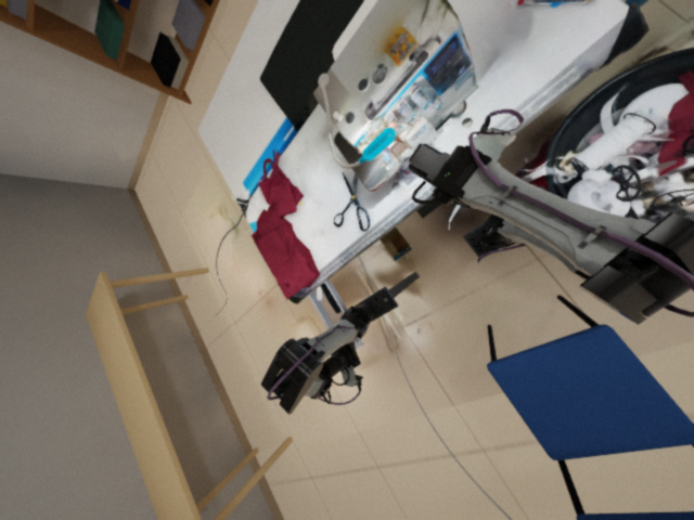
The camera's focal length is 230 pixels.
**Range to the spot at (310, 111)? (in mm)**
852 millimeters

**Range to the spot at (638, 168)? (in mm)**
623 millimeters

**Range to the chair at pixel (561, 384)? (in mm)**
783 millimeters

**Range to the black round tub at pixel (583, 119)? (in mm)**
677 millimeters

**Range to the spot at (283, 75)? (in mm)**
880 millimeters

**Range to the spot at (364, 317)? (in mm)**
747 millimeters

